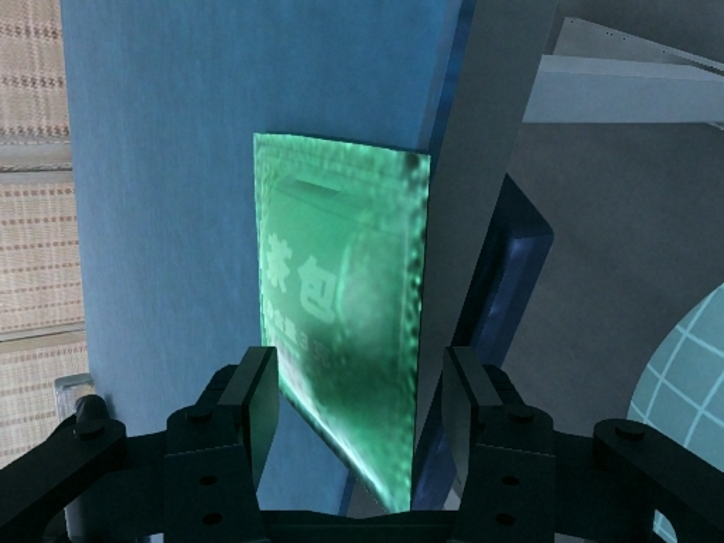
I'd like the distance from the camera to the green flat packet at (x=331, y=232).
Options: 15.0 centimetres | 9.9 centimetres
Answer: 15.0 centimetres
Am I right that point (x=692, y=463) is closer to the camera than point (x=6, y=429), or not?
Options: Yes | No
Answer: Yes
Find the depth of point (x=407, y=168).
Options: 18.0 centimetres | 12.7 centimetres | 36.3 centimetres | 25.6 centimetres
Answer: 12.7 centimetres
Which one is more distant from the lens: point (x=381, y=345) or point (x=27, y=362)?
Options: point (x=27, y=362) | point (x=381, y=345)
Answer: point (x=27, y=362)
